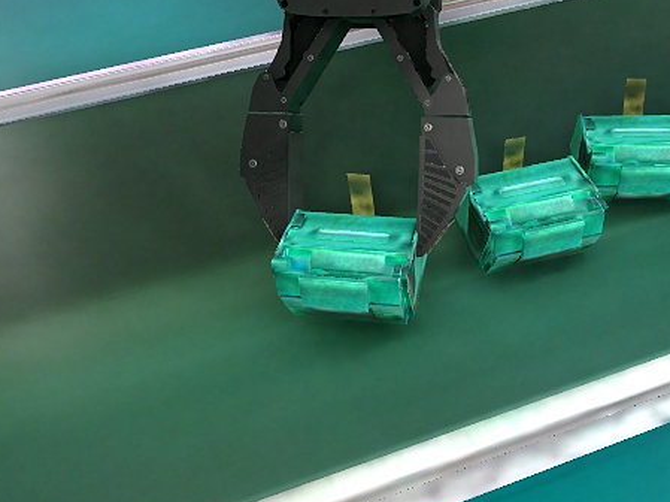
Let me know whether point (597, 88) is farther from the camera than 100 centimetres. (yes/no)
No.
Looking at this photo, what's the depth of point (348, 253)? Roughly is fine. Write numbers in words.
Forty-two centimetres.
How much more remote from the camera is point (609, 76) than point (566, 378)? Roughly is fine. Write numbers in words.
Twenty-two centimetres.
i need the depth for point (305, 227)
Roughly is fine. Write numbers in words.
Forty-four centimetres.
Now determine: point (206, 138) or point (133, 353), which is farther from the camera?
Point (206, 138).
